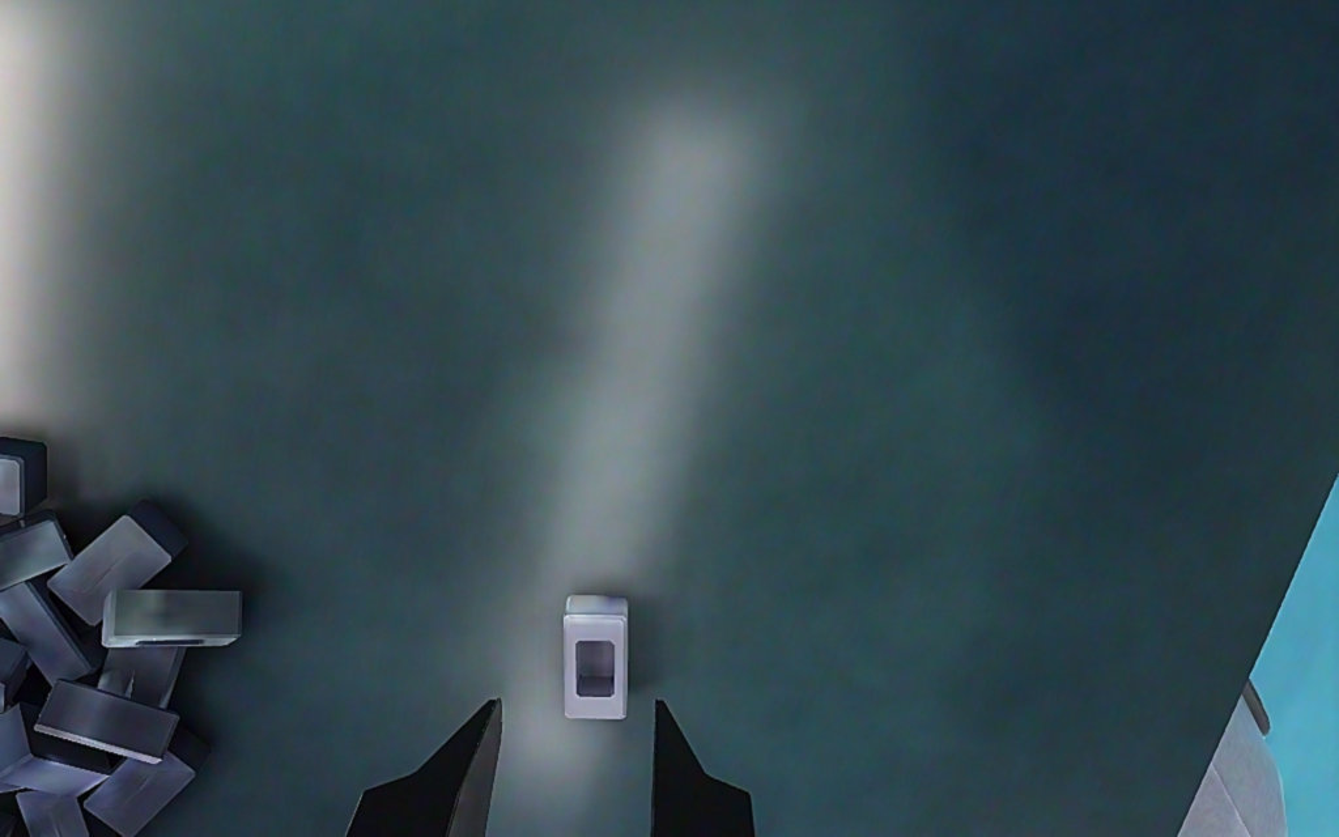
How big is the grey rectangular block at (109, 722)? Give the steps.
Actual size ~ 1.9 cm
Opposite edges: (45, 703), (169, 740)
Apparent size = sqrt((169 - 45)**2 + (740 - 703)**2) = 129 px
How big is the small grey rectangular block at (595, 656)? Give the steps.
Actual size ~ 2.1 cm
Opposite edges: (595, 595), (595, 717)
Apparent size = 717 - 595 = 122 px
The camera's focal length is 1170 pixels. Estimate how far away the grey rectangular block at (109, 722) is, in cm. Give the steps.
Depth = focal length * actual size / apparent size = 1170 * 1.9 / 129 = 17.2 cm
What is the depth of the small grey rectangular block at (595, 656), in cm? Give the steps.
Depth = focal length * actual size / apparent size = 1170 * 2.1 / 122 = 20.1 cm
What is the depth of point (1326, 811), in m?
1.095
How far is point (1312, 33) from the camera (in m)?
0.173
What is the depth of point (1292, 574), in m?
0.200
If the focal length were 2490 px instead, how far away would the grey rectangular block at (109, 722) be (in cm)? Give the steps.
Depth = focal length * actual size / apparent size = 2490 * 1.9 / 129 = 36.7 cm
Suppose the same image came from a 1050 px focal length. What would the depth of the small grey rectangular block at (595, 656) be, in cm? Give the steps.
Depth = focal length * actual size / apparent size = 1050 * 2.1 / 122 = 18.1 cm
